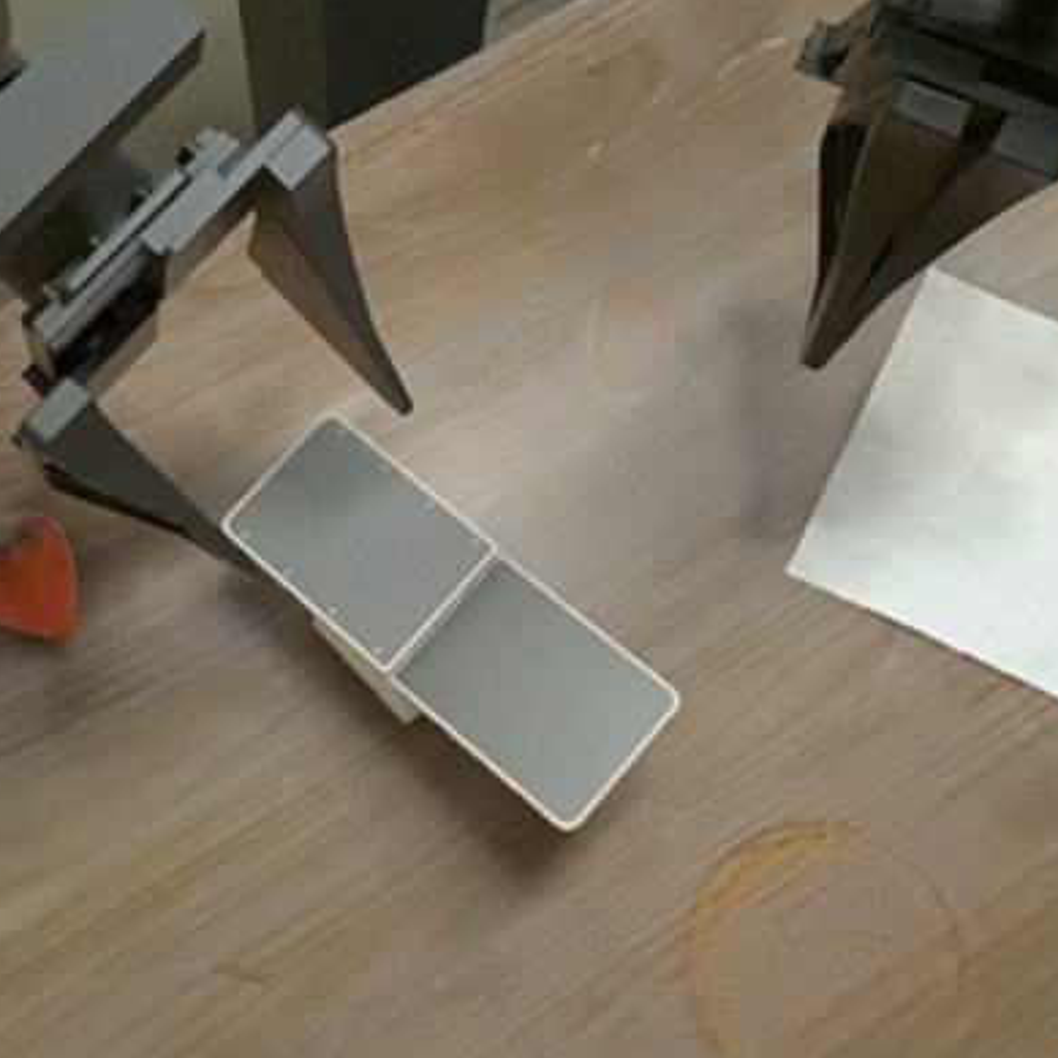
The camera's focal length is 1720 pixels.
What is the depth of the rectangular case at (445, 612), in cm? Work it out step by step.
Actual size ~ 16.5 cm
Edges: (274, 465), (628, 769)
Apparent size = sqrt((628 - 274)**2 + (769 - 465)**2) = 467 px
Depth = focal length * actual size / apparent size = 1720 * 16.5 / 467 = 60.8 cm
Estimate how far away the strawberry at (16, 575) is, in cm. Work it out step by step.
Actual size ~ 4.3 cm
Edges: (16, 514), (16, 628)
Apparent size = 628 - 514 = 114 px
Depth = focal length * actual size / apparent size = 1720 * 4.3 / 114 = 64.9 cm
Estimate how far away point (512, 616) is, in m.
0.605
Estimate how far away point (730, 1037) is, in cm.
61.9
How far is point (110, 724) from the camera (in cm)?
66.2
